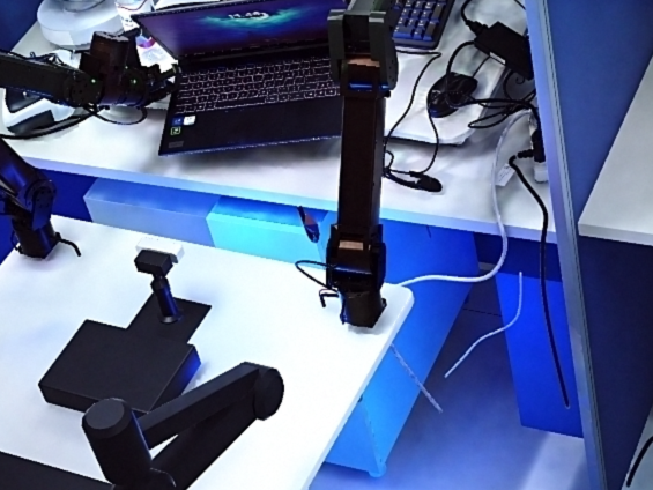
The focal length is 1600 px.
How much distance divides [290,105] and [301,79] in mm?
63

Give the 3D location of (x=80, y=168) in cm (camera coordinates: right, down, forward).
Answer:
(-43.1, -13.5, 278.7)

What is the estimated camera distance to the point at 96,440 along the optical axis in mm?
1787

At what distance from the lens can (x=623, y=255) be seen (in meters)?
2.716

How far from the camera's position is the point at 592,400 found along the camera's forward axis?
2657 mm

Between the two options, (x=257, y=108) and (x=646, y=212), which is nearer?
(x=646, y=212)

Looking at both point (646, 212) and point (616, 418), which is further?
point (616, 418)

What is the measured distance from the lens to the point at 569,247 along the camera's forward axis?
2407 mm

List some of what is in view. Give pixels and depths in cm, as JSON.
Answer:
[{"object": "white cable", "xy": [498, 180], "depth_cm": 251.6}]

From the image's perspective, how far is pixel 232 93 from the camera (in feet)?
8.906

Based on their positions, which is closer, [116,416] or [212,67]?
[116,416]

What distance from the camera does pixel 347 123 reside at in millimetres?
2277

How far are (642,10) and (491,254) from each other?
0.940 m

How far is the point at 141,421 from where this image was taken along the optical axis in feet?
6.164

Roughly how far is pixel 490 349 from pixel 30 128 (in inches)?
41.72

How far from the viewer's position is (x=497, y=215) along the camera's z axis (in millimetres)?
2460

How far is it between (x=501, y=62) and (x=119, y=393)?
0.855 metres

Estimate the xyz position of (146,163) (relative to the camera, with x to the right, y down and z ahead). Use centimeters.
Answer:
(-31.1, -14.0, 274.5)
